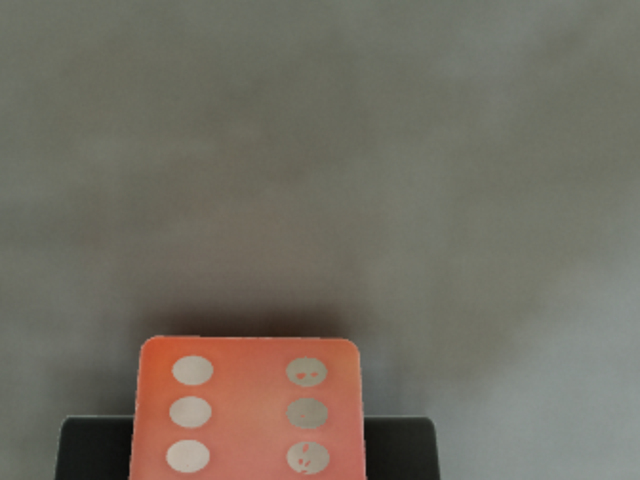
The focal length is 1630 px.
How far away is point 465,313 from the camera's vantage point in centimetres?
11.9

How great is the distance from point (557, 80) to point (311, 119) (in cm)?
1.5

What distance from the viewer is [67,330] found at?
12.0 centimetres

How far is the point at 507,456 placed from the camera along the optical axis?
0.135 metres

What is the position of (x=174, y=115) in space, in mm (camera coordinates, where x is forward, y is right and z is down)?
(103, -9, -8)

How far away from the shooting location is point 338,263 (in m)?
0.115

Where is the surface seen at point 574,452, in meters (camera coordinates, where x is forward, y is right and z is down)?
(0.135, 0.021, 0.018)

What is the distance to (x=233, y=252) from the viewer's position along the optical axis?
0.372 ft

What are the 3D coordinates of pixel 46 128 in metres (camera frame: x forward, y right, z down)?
(0.103, -0.017, -0.007)

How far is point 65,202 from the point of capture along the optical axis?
109 mm

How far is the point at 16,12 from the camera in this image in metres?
0.096

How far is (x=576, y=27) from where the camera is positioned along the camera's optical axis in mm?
97

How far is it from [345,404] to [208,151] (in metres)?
0.019

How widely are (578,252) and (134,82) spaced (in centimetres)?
3.4

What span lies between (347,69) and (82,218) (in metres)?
0.023

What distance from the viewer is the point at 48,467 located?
0.445 ft
